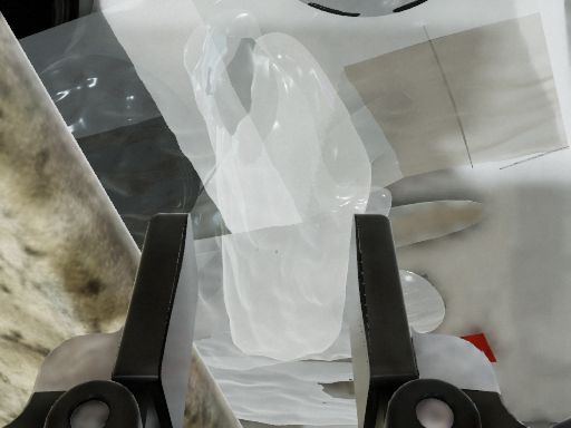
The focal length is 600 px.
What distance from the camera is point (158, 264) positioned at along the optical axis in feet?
0.332

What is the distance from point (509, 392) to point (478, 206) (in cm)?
14.4

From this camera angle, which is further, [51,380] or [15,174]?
[15,174]

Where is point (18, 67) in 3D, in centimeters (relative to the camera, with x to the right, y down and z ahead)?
(-7.5, -4.1, 17.0)

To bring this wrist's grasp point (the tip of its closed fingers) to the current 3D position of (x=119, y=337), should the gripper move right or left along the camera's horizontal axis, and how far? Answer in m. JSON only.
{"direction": "left", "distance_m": 0.023}

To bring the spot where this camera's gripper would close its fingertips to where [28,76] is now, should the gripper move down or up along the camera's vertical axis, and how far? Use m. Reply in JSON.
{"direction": "up", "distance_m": 0.046}

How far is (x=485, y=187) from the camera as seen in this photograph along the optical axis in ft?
0.897

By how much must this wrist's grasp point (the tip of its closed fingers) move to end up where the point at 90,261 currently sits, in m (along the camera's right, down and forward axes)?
(-0.059, 0.008, 0.071)

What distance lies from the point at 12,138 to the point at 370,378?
127 millimetres

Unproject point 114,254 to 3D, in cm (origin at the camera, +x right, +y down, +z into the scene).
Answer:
(-5.7, 1.4, 20.1)

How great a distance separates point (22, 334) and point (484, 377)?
17.3cm

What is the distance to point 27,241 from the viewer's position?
0.179 m

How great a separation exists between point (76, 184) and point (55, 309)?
0.138ft

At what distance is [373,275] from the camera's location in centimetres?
9.9

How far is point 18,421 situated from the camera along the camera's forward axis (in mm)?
82

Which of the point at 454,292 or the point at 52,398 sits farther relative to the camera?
the point at 454,292

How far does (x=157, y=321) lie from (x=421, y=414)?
0.041 m

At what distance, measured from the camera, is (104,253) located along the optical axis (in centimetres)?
19.6

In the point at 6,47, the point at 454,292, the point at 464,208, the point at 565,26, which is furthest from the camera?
the point at 454,292

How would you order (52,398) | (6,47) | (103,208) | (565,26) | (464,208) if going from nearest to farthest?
1. (52,398)
2. (6,47)
3. (103,208)
4. (565,26)
5. (464,208)

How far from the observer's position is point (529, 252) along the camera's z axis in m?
0.290

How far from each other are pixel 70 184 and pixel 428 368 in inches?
5.25

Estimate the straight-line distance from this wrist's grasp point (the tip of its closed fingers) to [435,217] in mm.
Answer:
175

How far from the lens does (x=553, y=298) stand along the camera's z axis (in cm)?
30.3

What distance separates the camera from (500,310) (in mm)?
317

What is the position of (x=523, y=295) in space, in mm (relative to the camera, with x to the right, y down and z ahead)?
(121, 42, 307)

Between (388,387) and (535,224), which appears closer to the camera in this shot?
(388,387)
